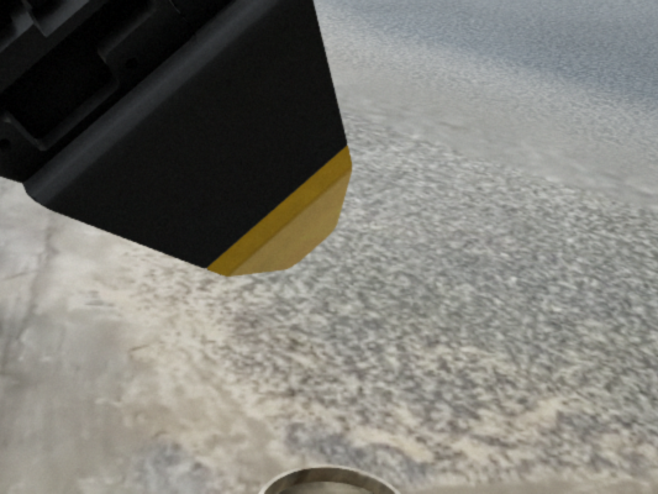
From where the camera stands, is the large metal ring at x=294, y=479 or point x=77, y=114 closer? point x=77, y=114
From where the camera stands, is point x=224, y=35 or point x=320, y=234 closer? point x=224, y=35
From where the camera stands, is point x=347, y=471 or point x=51, y=164 closer? point x=51, y=164
